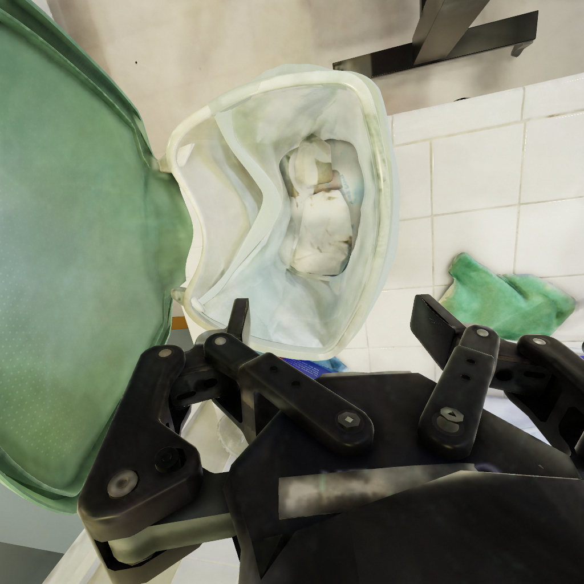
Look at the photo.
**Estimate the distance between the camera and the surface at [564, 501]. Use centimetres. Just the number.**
3.6

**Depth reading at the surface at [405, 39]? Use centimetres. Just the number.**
110.0

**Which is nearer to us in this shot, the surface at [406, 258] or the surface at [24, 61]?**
surface at [24, 61]

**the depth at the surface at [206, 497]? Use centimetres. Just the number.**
7.1

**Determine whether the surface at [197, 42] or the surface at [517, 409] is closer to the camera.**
surface at [517, 409]

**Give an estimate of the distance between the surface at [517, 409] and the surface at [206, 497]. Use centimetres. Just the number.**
61.8

